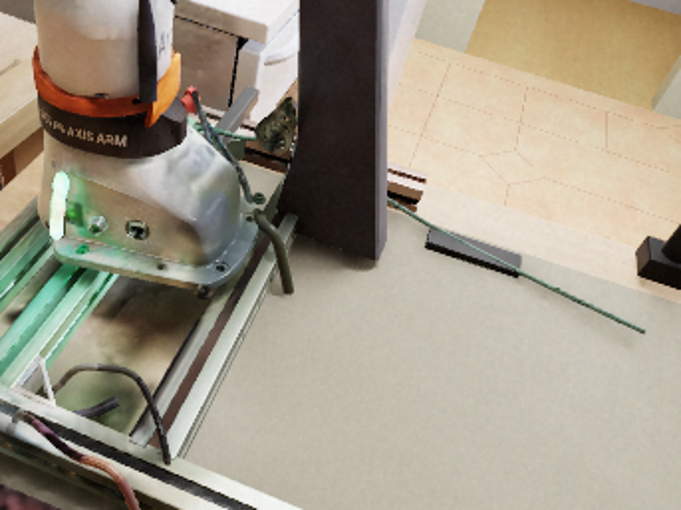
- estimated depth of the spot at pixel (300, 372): 63.4 centimeters.
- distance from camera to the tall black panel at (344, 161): 68.9 centimeters.
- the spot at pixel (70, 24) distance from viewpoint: 48.3 centimeters.
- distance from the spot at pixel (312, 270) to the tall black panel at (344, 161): 12.7 centimeters.
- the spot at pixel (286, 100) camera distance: 67.1 centimeters.
